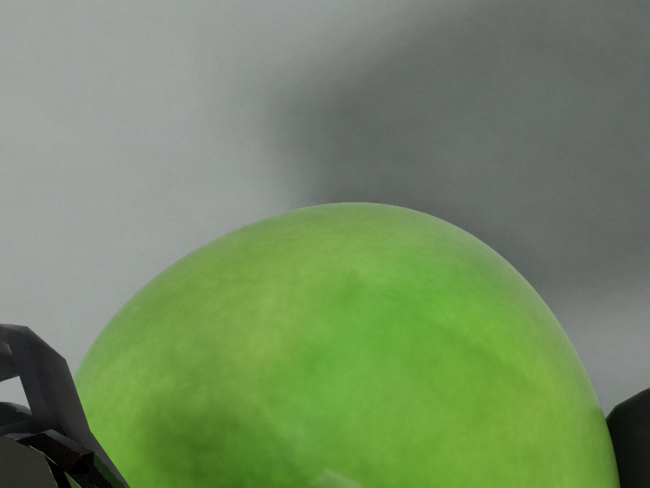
The point at <194, 244> sits deeper in the scene than the point at <533, 210>, by 0.03 m.
From the lens, the point at <326, 95> is about 0.16 m away.
In this image, the depth of the point at <476, 155> is roughly 0.16 m.
The depth gap between the point at <609, 49> and the farther point at <303, 108> is 0.02 m.
The point at <141, 173> has a depth from the camera of 0.18 m.
A straight line from the point at <194, 244> to the point at <476, 155> would be 0.07 m long.
